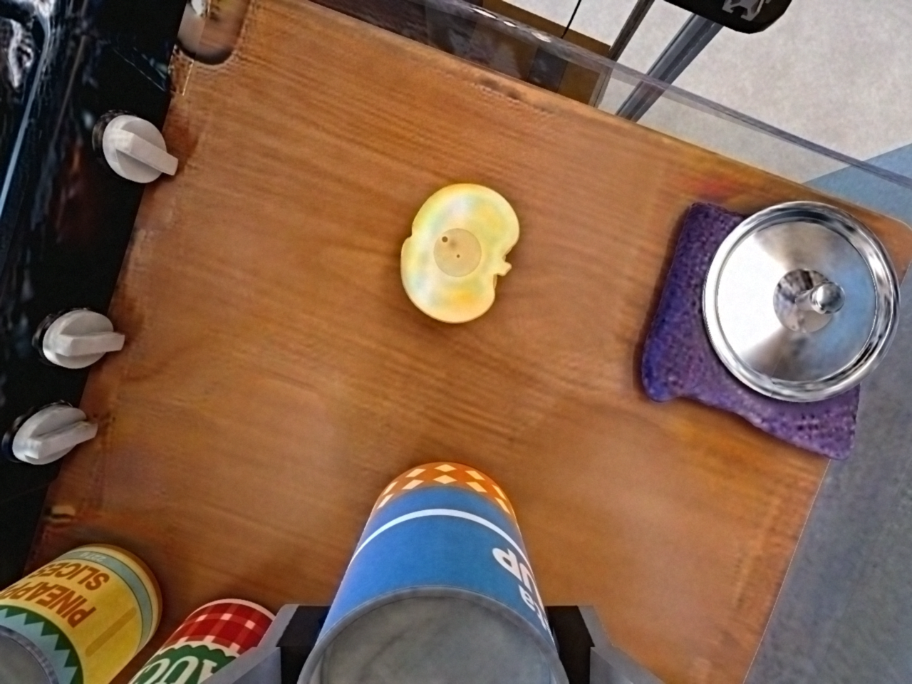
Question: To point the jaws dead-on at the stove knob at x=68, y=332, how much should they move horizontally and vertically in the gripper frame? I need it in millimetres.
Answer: Shift 169 mm left and 90 mm up.

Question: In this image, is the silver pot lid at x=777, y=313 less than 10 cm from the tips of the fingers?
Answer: no

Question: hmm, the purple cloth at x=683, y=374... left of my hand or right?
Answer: From what I can see, right.

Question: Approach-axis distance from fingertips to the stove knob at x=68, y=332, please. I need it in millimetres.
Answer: Roughly 55 mm ahead of the tips.

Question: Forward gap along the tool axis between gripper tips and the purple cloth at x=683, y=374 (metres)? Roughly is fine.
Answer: Roughly 0.07 m ahead of the tips.

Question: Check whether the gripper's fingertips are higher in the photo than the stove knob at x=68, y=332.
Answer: No.

